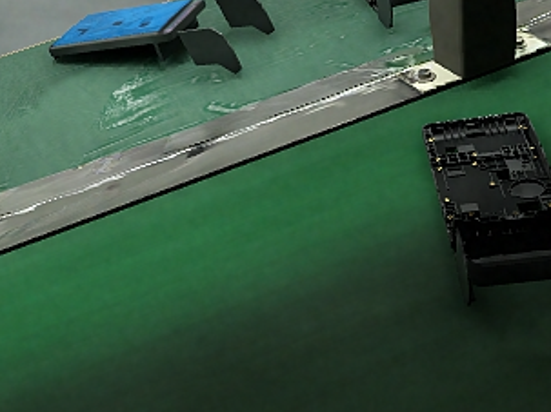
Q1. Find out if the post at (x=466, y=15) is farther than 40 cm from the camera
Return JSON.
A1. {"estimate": true}

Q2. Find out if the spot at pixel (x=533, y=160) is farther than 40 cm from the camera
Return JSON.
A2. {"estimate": true}

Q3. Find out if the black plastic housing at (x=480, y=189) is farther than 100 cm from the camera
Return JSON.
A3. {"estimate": false}

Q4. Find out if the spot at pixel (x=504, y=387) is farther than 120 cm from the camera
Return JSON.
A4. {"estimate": false}

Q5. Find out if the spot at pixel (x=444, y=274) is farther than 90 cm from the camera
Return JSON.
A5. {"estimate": false}

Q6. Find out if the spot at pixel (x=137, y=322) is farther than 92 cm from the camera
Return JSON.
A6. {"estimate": false}

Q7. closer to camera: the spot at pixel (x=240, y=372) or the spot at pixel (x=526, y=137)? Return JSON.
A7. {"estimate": "spot at pixel (x=240, y=372)"}

